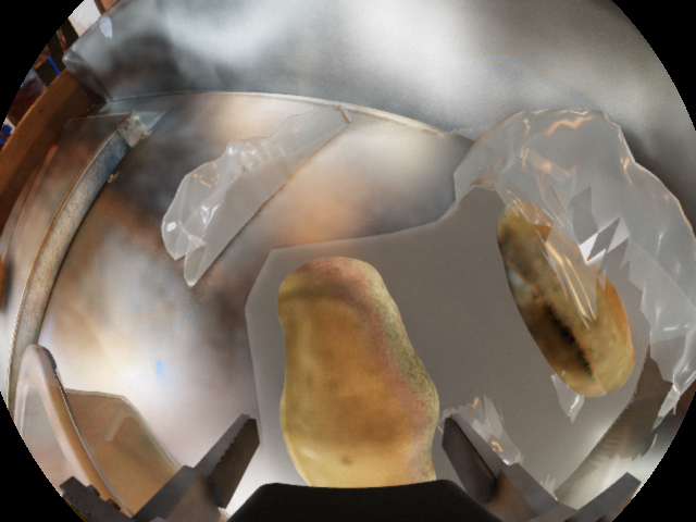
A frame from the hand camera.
camera depth of the clear plastic scrap at 201,196: 12.6 centimetres.
the spot at pixel 406,129 observed depth: 17.5 centimetres.
the clear plastic scrap at 201,196–the spot at pixel 381,433 distance: 14.4 centimetres.
the spot at pixel 356,348 z-depth: 8.7 centimetres.
range the spot at pixel 343,83 to the spot at pixel 406,129: 6.5 centimetres.
the spot at pixel 381,433 depth estimate: 7.4 centimetres.
